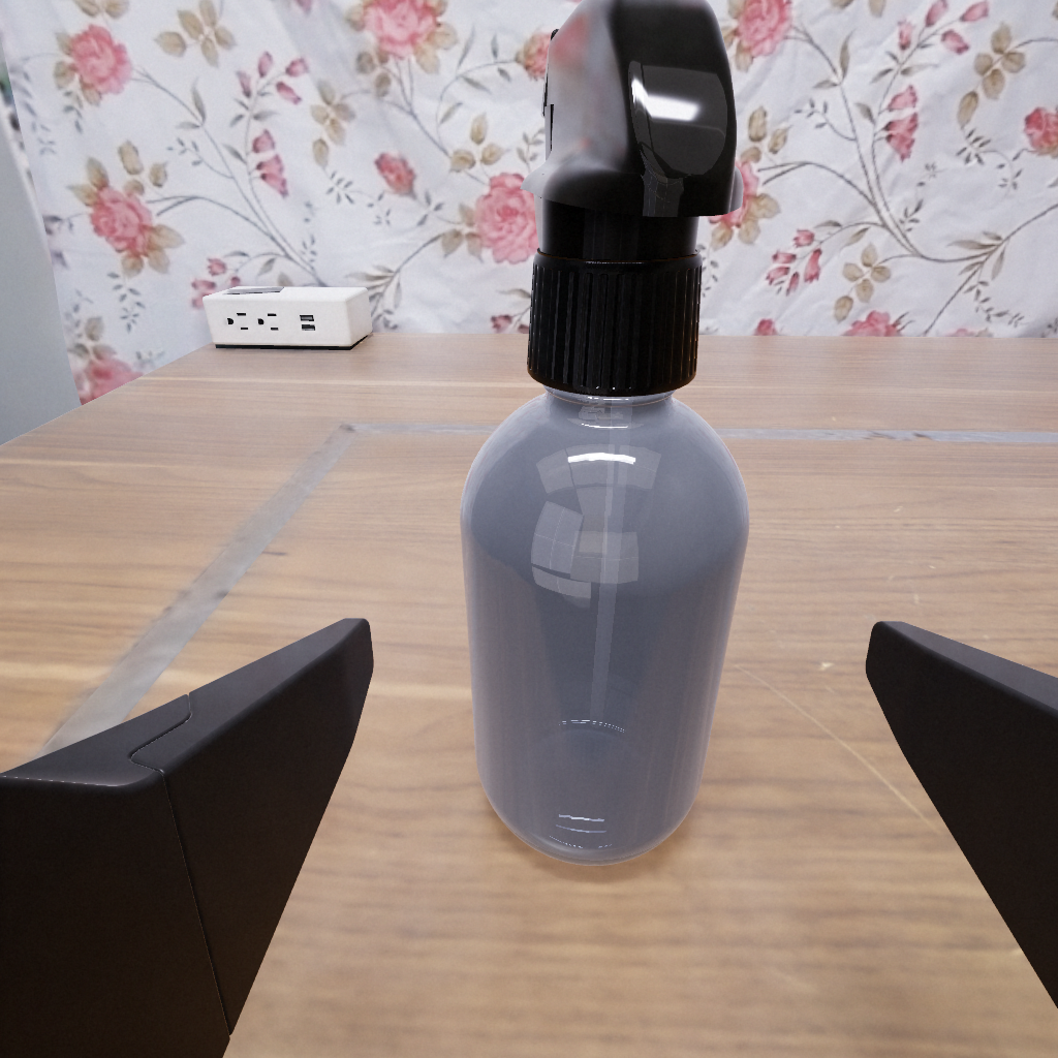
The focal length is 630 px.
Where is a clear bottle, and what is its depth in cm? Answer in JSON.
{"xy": [583, 651], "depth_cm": 12.0}
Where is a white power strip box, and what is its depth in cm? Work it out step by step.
Location: (276, 317)
Edge pixels: (206, 317), (370, 319)
Apparent size = sqrt((370 - 206)^2 + (319 - 317)^2) = 164 px
True size: about 15.2 cm
Depth = focal length * true size / apparent size = 630 * 15.2 / 164 = 58.4 cm
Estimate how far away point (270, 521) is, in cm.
32.2
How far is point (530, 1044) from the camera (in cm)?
13.1
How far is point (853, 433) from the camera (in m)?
0.42
